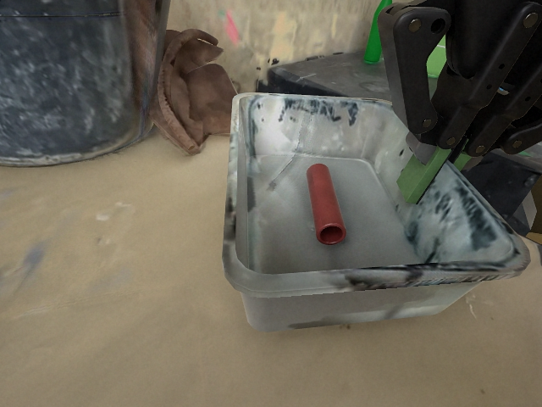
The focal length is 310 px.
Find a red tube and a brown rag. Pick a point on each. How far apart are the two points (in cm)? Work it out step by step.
Red tube: at (328, 201), depth ≈ 18.9 cm
Brown rag: at (194, 97), depth ≈ 36.4 cm
Gap in the image plane ≈ 17.5 cm
Depth gap = 36.4 − 18.9 = 17.5 cm
Straight-line distance = √(gap in the image plane² + depth gap²) = √(17.5² + 17.5²) = 24.7 cm
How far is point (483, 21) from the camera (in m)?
0.13
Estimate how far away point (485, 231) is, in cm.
14.1
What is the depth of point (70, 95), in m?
0.25
